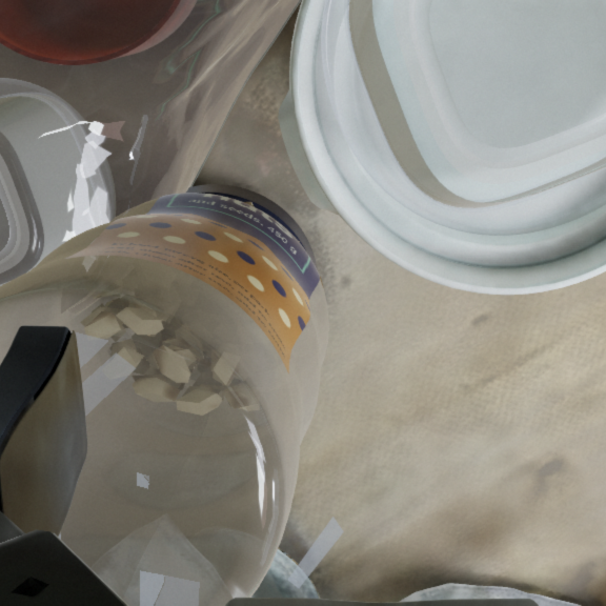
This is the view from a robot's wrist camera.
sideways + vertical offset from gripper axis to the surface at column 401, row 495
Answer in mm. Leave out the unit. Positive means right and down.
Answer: [4, 165]
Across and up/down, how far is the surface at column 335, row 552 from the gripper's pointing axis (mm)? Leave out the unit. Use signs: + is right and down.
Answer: [-20, 187]
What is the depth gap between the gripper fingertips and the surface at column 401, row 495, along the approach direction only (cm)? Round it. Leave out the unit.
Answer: 21
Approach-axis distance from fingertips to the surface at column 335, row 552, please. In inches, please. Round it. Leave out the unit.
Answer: 8
